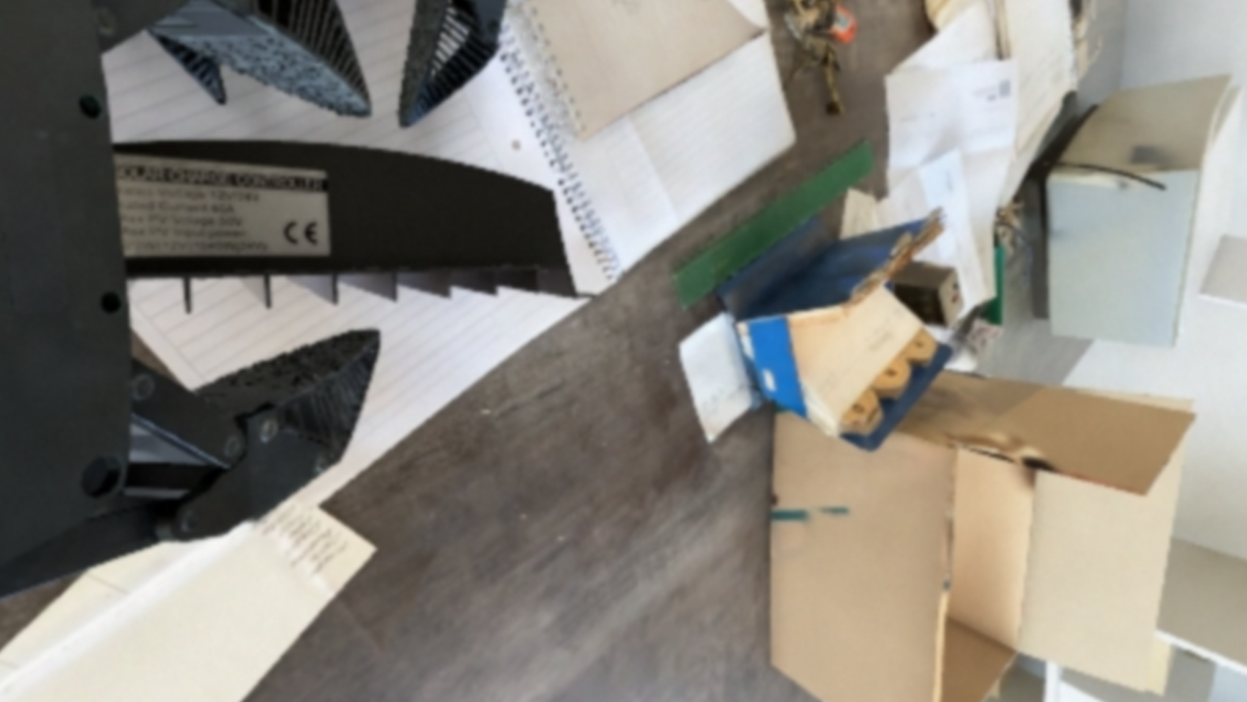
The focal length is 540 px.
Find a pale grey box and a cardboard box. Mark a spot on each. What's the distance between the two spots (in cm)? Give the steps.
Pale grey box: at (1077, 224), depth ≈ 77.9 cm
Cardboard box: at (907, 615), depth ≈ 44.1 cm
Offset in the image plane ≈ 58.0 cm
Depth offset = 77.9 - 44.1 = 33.8 cm
Distance = sqrt(offset in the image plane^2 + depth offset^2) = sqrt(58.0^2 + 33.8^2) = 67.1 cm
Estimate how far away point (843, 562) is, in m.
0.481
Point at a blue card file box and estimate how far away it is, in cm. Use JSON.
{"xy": [813, 254], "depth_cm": 50.2}
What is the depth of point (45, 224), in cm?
6.2
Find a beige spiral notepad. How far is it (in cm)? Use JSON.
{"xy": [601, 26], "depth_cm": 33.1}
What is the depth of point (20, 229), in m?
0.060
